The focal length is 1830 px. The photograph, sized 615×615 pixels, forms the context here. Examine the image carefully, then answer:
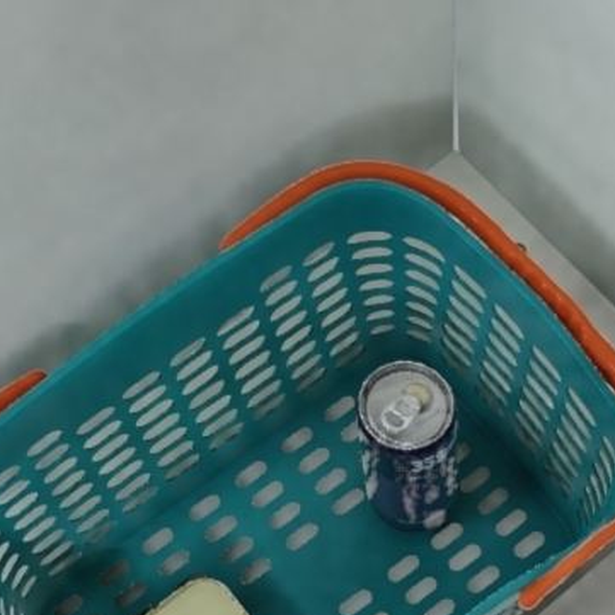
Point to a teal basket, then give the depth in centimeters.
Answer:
(389, 206), 106.2 centimeters

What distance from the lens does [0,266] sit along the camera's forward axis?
0.981 metres

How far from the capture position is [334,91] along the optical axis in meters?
1.096

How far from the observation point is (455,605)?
114.1cm

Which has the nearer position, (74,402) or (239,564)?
(74,402)

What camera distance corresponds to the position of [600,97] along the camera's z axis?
1.042m

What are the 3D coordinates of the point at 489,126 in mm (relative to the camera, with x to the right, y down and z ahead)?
(120, -119, 1211)

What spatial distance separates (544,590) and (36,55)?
0.368m

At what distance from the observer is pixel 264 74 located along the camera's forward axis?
3.361 feet

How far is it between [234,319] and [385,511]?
0.186 metres

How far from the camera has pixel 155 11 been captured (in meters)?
0.906

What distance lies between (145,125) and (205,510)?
1.009ft

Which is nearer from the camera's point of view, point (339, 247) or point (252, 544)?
point (339, 247)

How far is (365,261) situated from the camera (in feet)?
3.648

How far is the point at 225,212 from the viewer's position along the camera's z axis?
1114 mm

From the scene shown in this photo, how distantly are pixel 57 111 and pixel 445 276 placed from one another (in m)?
0.291

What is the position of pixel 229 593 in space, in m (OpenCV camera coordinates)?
(-0.047, 0.173, 1.102)
